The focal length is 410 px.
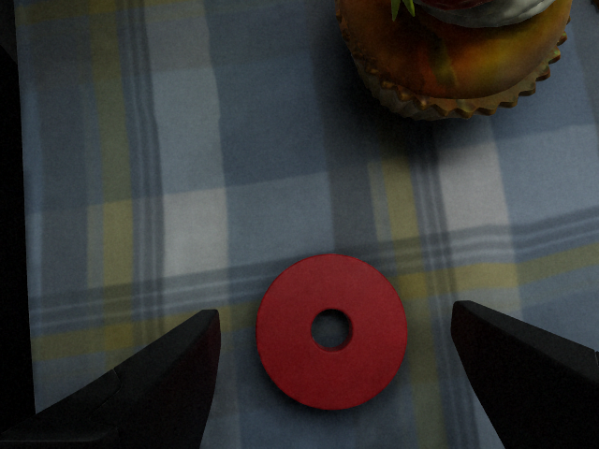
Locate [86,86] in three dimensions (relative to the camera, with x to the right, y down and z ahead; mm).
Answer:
(-70, -45, 135)

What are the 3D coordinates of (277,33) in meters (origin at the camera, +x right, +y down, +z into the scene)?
(-0.007, -0.065, 0.139)

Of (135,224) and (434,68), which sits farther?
(135,224)

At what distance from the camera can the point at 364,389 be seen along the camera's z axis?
0.116 m

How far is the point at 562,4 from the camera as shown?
3.83 inches

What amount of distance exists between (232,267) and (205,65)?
68 millimetres

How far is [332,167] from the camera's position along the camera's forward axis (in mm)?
133

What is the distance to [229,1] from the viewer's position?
0.140m

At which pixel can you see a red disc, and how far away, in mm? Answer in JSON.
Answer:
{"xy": [288, 361], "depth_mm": 117}

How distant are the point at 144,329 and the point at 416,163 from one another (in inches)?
3.94

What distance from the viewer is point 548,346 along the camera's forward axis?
0.077 m

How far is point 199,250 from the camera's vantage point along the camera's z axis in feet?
0.422

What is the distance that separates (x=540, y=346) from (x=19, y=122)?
92.7 centimetres

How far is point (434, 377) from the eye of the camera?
0.410ft

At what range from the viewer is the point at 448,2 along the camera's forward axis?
80 millimetres

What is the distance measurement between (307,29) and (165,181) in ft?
0.229

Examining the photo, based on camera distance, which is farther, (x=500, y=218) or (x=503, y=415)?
(x=500, y=218)
